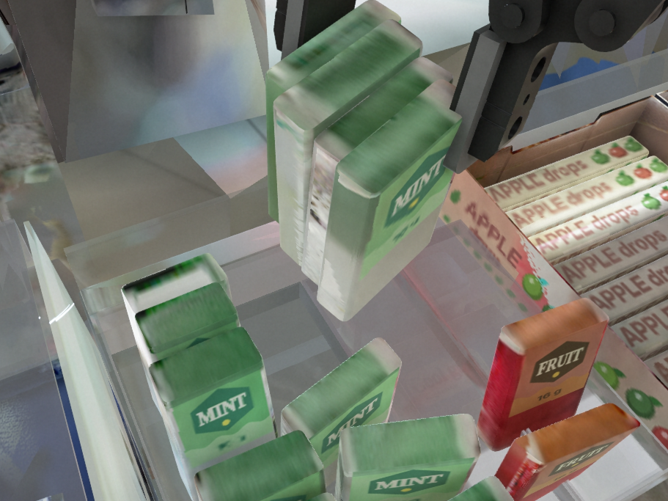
The image puts the green mint box @ (375, 220) at a depth of 17 cm.
Weighing the spot at (494, 71) against the red orange candy box @ (582, 447) for camera distance, the nearer is the spot at (494, 71).
Judging by eye, the spot at (320, 160) is 17 cm from the camera.
The distance between the lens and the spot at (471, 128) is 17 cm.
